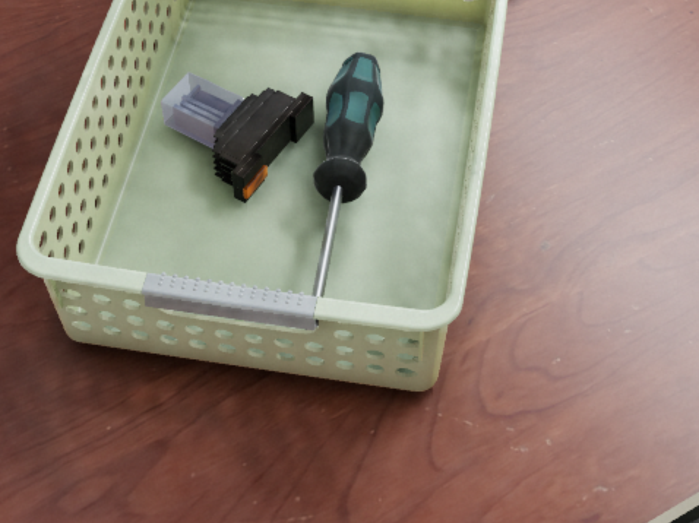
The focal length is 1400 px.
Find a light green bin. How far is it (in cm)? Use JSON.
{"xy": [201, 249], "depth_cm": 75.4}
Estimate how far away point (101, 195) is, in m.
0.754
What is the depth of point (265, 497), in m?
0.662
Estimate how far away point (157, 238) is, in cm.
75.9
